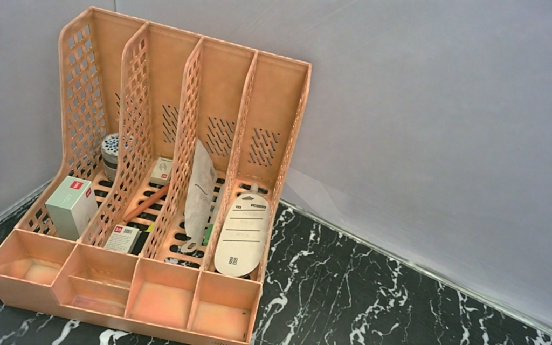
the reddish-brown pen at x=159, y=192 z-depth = 0.625 metres
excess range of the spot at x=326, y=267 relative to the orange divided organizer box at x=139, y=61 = 0.096 metres
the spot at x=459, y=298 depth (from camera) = 0.612 metres
